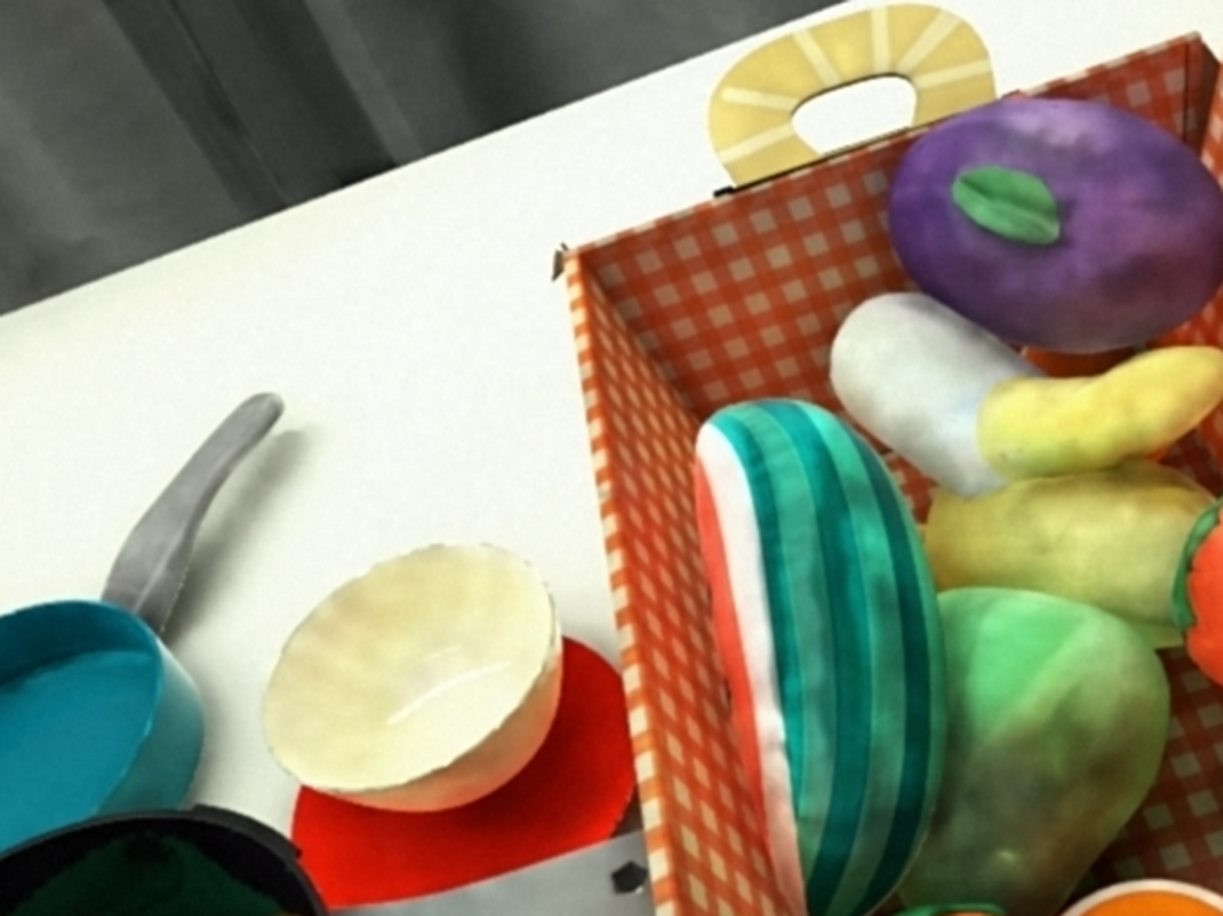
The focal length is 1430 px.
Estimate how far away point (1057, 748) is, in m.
0.286
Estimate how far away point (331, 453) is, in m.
0.504
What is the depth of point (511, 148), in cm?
60.6
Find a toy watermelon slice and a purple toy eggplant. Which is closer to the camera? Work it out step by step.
Toy watermelon slice: at (781, 530), depth ≈ 29.3 cm
Purple toy eggplant: at (1050, 275), depth ≈ 32.7 cm
Compare the depths: 29.3 < 32.7
Closer to the camera: toy watermelon slice
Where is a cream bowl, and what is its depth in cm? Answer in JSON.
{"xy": [418, 711], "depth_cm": 40.5}
